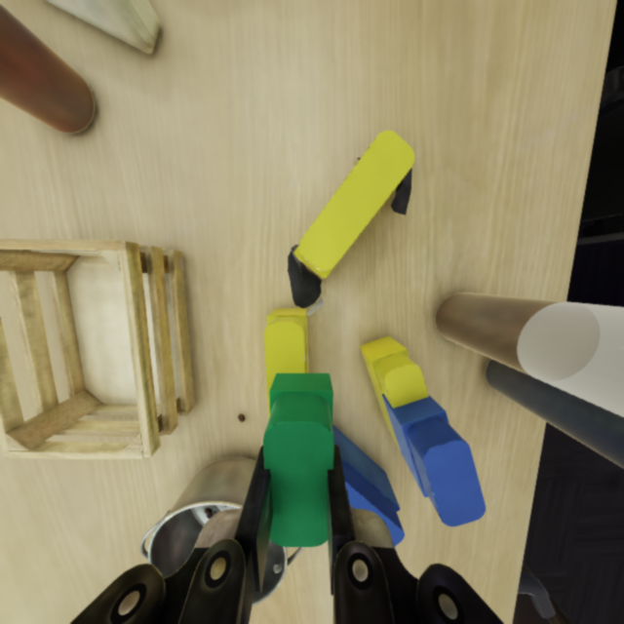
Input: What distance separates the wooden basket @ [112, 314] from the camera in centimeters? Number only.
Output: 19.4
Input: What distance separates the red brown sauce bottle @ [47, 78] from the camera in centimeters? Number only.
Output: 13.8
Input: What distance separates the spot at pixel [263, 620] from the camera in centimeters? Number only.
Output: 26.6
Input: What distance separates the blue toy block @ [438, 475] from the camera in centimeters? Number only.
Output: 12.0
Input: What distance separates the yellow toy block @ [344, 205] from the camera in centimeters? Number only.
Output: 12.9
Input: What distance separates the green toy block @ [294, 521] from the camera in centimeters? Number only.
Output: 8.6
Input: How far does the spot at pixel [70, 39] lie from the point of view of this shot in centimeters? Number only.
Output: 16.2
